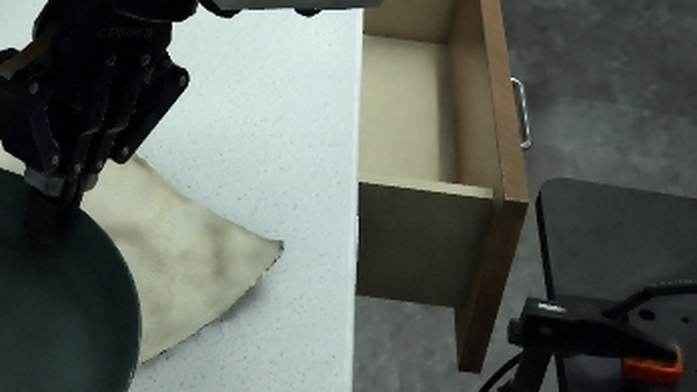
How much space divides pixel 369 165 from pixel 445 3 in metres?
0.24

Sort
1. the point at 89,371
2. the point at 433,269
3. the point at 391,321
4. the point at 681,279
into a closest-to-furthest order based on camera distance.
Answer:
1. the point at 89,371
2. the point at 681,279
3. the point at 433,269
4. the point at 391,321

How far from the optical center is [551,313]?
0.78 metres

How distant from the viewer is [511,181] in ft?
2.98

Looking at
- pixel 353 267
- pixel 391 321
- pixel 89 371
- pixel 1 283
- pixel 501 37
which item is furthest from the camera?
pixel 391 321

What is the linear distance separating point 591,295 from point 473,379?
3.532 ft

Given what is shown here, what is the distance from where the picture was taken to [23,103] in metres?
0.54

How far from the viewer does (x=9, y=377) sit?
1.813 feet

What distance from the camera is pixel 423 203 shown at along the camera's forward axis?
934 mm

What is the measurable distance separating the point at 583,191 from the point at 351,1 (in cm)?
44.0

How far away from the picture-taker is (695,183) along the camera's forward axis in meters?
2.41

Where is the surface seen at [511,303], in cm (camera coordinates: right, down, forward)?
(26.1, 17.1, 207.3)

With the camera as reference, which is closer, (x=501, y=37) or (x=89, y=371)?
(x=89, y=371)

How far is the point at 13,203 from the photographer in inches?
24.50

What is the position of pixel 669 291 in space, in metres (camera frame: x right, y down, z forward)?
(0.188, 0.055, 0.764)

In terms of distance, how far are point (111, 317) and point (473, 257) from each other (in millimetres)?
435

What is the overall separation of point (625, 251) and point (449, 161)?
9.97 inches

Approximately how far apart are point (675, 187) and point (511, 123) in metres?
1.50

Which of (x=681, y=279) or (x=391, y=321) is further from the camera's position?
(x=391, y=321)

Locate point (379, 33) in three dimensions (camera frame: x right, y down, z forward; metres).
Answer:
(0.031, -0.165, 1.285)

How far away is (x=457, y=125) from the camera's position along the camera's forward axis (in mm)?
1157

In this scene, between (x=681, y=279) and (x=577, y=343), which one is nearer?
(x=577, y=343)

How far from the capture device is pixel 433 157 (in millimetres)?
1135
